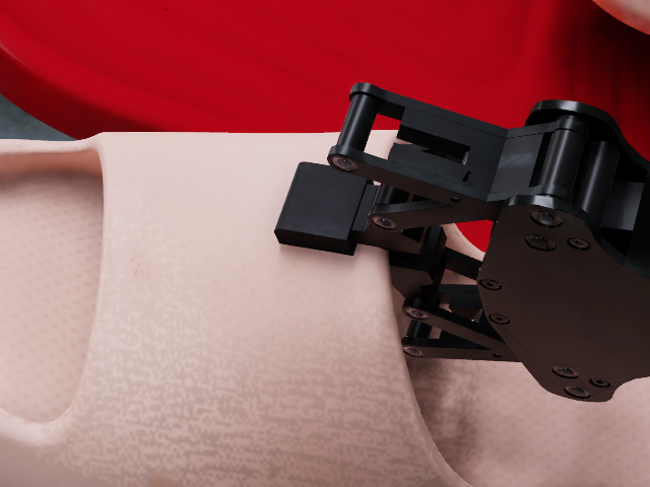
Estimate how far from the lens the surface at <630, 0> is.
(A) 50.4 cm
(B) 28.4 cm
A

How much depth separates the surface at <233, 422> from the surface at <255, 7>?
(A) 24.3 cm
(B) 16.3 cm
B

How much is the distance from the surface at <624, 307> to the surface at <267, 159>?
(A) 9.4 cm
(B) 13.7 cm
A

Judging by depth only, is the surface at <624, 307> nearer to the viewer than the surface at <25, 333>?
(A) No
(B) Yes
B

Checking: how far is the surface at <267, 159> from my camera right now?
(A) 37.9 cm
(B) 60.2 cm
A

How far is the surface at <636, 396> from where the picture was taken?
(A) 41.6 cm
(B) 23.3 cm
A

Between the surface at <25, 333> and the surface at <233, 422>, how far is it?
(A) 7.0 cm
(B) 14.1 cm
A

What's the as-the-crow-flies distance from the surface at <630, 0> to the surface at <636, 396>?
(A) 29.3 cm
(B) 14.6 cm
B

